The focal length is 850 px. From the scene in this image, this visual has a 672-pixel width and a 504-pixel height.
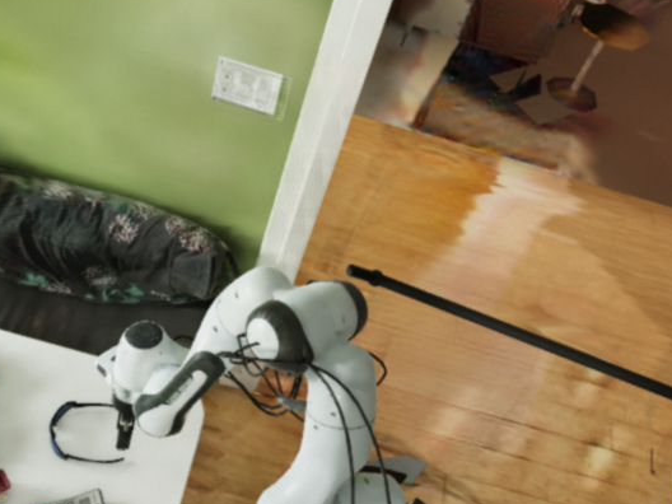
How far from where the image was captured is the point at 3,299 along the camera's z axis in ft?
7.300

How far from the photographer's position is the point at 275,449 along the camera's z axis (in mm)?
2705

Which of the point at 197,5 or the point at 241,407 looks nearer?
the point at 197,5

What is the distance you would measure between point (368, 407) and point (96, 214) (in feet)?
4.015

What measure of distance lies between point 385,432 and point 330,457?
1.588 meters

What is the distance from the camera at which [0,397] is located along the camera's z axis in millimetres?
1809

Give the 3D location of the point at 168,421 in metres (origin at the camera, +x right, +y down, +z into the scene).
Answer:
(-0.301, 0.306, 1.507)

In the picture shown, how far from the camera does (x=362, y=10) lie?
1798 mm

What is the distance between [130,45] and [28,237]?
628mm

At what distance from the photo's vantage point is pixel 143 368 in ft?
5.145

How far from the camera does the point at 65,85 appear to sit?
211.3cm

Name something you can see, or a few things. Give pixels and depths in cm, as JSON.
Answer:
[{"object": "dark sunglasses", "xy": [52, 437], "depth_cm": 173.8}, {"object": "dark floral bolster cushion", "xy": [185, 257], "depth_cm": 223.2}]

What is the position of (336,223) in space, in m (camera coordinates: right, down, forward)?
(0.002, -0.117, 3.450)

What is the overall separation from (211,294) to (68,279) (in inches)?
16.10

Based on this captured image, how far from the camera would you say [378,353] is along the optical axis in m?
3.066

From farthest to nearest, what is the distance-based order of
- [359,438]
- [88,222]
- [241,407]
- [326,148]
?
[241,407], [88,222], [326,148], [359,438]

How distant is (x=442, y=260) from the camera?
3.466 meters

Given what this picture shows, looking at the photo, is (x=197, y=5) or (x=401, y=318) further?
(x=401, y=318)
